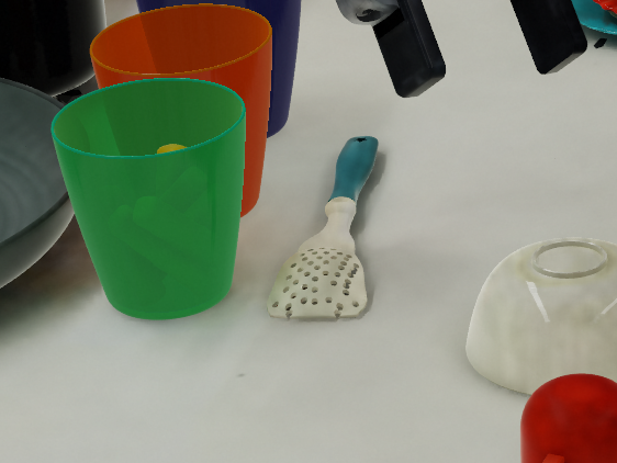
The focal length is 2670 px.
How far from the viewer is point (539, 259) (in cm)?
100.3

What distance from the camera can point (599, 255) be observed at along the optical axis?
1002mm

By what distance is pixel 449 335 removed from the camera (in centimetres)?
103.2

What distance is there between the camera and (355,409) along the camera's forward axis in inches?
38.85

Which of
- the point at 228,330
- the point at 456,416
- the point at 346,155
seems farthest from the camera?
the point at 346,155

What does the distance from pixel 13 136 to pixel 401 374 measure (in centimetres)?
27.6

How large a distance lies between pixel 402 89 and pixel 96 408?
0.211 metres

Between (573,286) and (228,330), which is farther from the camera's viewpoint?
(228,330)

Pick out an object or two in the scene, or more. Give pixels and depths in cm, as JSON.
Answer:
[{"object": "green cup", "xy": [137, 224], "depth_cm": 103.2}, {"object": "cream bowl", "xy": [515, 337], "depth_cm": 98.4}, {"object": "slotted utensil", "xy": [327, 251], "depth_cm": 107.6}]

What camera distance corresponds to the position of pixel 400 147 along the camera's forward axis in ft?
3.920

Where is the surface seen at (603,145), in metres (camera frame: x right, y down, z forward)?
(0.130, -0.038, 1.178)

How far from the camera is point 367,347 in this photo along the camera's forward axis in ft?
3.377

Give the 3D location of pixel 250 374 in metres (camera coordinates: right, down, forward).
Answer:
(-0.022, 0.055, 1.018)

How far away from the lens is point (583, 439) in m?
0.856

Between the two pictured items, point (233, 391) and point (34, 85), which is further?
point (34, 85)

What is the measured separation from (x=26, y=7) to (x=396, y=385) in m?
0.321

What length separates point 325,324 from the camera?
1049mm

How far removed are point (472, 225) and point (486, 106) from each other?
0.406 feet
